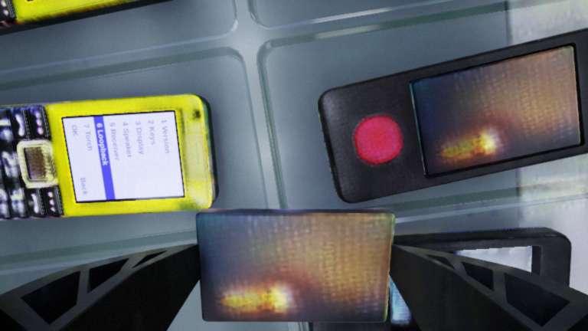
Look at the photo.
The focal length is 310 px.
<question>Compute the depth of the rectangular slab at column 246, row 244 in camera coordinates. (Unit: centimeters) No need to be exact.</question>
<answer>11 cm.</answer>
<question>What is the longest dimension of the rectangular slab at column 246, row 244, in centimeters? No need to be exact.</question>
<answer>7 cm.</answer>
